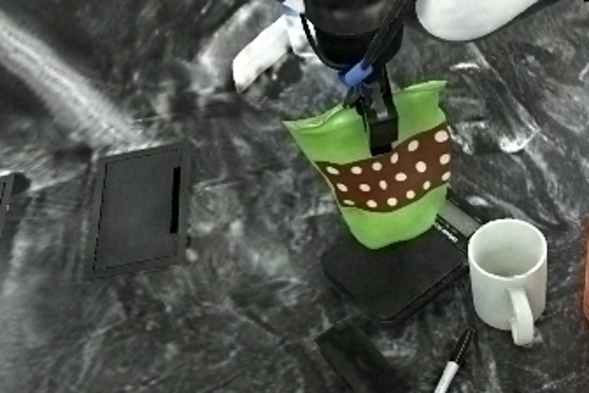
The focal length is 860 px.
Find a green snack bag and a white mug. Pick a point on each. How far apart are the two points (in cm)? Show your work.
Green snack bag: pixel (395, 195), depth ≈ 90.4 cm
White mug: pixel (518, 265), depth ≈ 97.7 cm
Difference in the image plane ≈ 16.0 cm
Depth difference = 97.7 − 90.4 = 7.3 cm
Straight-line distance = √(difference in the image plane² + depth difference²) = √(16.0² + 7.3²) = 17.6 cm
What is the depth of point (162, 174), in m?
1.19
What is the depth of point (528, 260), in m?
0.96
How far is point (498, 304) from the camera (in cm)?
91.3
